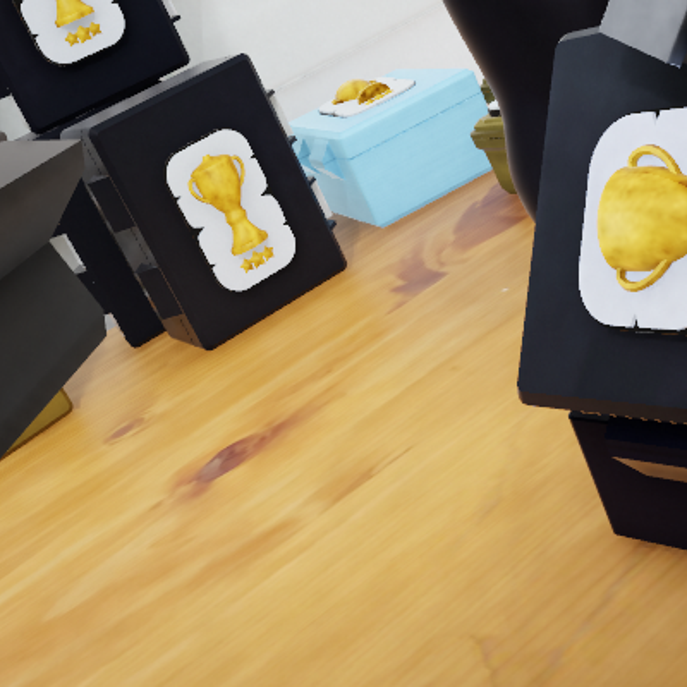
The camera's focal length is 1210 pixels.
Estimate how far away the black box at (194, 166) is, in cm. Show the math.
Real span ≈ 12.3 cm
Edges: (151, 85), (273, 313)
Span in pixels = √((273 − 151)² + (313 − 85)²) = 259 px
Distance from the camera = focal length × real span ÷ span in pixels = 1210 × 12.3 ÷ 259 = 57.5 cm
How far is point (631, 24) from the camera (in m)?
0.242
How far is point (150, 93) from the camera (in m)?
0.585
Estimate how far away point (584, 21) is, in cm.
43.9
